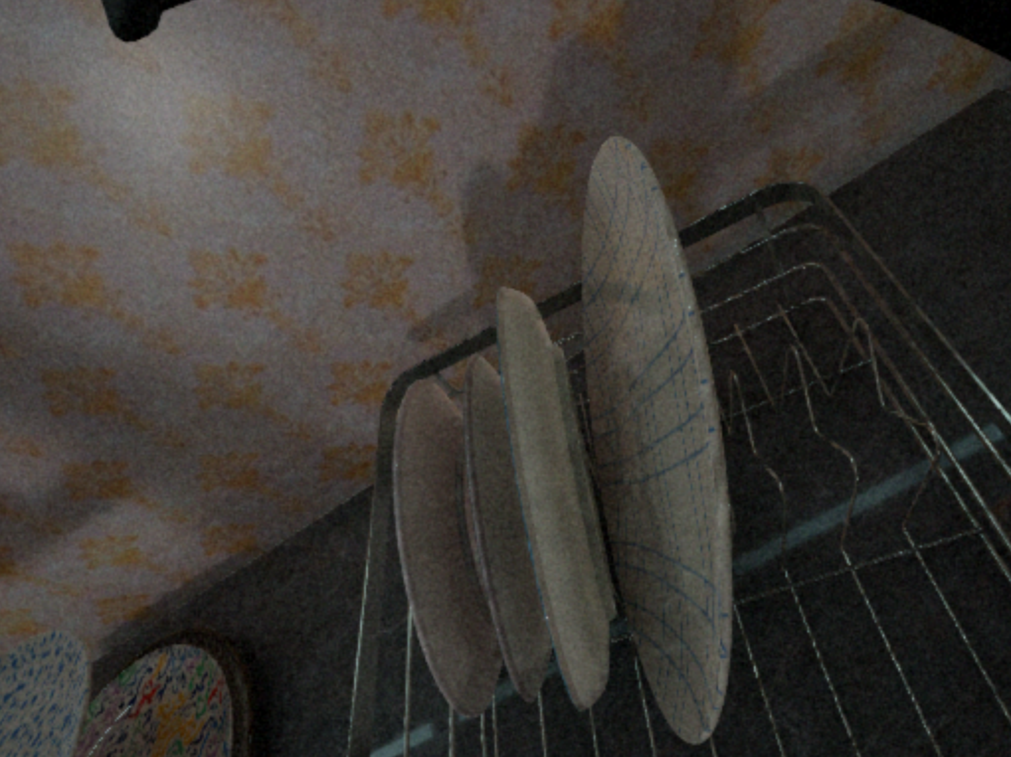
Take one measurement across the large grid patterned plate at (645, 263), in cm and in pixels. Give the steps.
Actual size: about 22.4 cm
Edges: (620, 136), (696, 744)
Size in pixels = sqrt((696 - 620)^2 + (744 - 136)^2) = 613 px
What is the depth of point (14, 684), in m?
0.405
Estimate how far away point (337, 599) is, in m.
0.499
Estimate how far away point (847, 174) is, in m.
0.466
